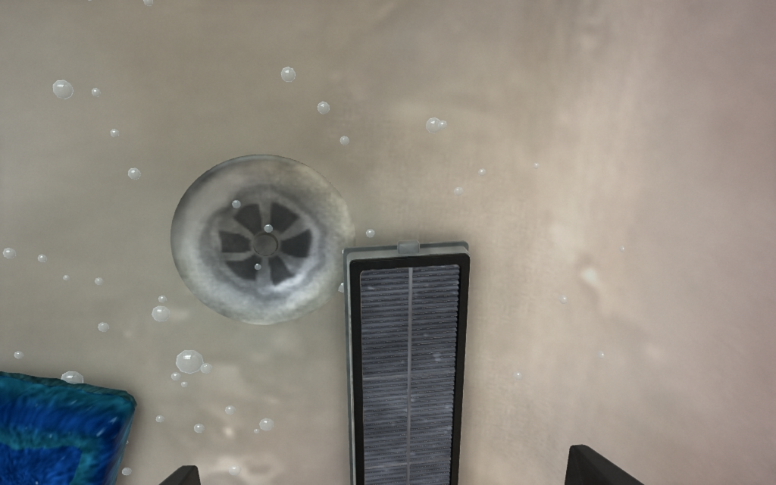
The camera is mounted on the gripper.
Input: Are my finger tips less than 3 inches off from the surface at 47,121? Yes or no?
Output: No.
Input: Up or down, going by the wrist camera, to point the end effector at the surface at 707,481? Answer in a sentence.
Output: It has to go down to point at the surface at 707,481.
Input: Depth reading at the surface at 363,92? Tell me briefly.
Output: Looks like 7.8 inches.
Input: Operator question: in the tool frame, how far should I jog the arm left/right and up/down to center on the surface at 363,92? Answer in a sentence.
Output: The gripper should go 0.1 inches to the left and 2.3 inches up.
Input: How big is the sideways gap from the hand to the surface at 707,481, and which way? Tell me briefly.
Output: Around 3.6 inches to the right.
